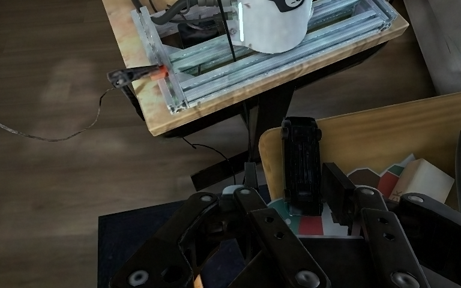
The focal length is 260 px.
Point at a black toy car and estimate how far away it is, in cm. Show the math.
Location: (309, 174)
Opposite edges: (301, 117), (304, 216)
Span in the image = √((304 - 301)² + (216 - 117)²) = 99 px
Actual span ≈ 6.8 cm
Distance from the camera = focal length · actual span / span in the image = 260 · 6.8 / 99 = 17.9 cm
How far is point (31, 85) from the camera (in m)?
1.40
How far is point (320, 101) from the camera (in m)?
1.28
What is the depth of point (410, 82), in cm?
129.4
